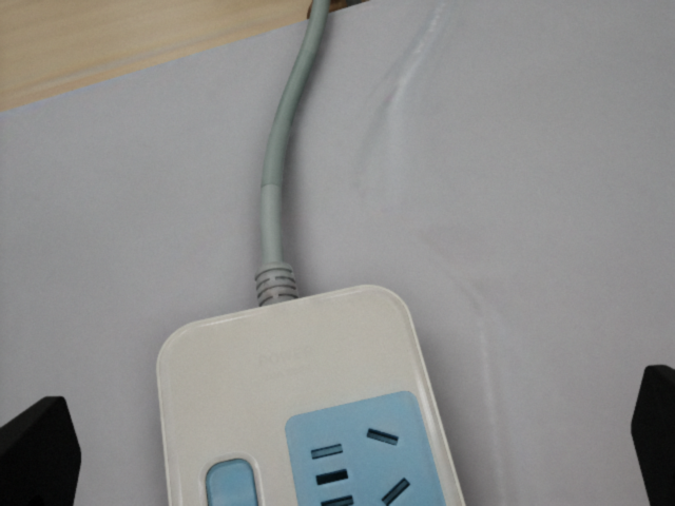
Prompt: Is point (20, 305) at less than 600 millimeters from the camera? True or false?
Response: true

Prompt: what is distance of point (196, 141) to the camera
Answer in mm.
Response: About 276 millimeters from the camera.

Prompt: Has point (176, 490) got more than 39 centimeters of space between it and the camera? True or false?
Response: false

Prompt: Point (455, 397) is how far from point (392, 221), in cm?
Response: Close to 6.4 centimeters.

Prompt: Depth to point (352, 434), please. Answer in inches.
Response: Somewhere near 7.4 inches.

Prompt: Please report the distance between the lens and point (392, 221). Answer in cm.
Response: About 25.3 centimeters from the camera.

